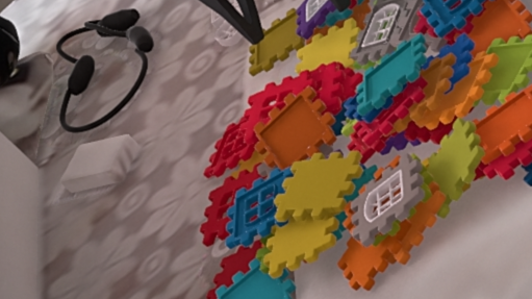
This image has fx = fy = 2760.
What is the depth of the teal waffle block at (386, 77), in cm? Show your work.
Real span ≈ 5.7 cm
Opposite edges: (357, 101), (425, 47)
Span in pixels = √((425 − 357)² + (101 − 47)²) = 87 px
Distance = focal length × real span ÷ span in pixels = 2760 × 5.7 ÷ 87 = 180.8 cm
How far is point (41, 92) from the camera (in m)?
2.192
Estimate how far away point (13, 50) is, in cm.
219.5
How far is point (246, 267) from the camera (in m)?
1.814
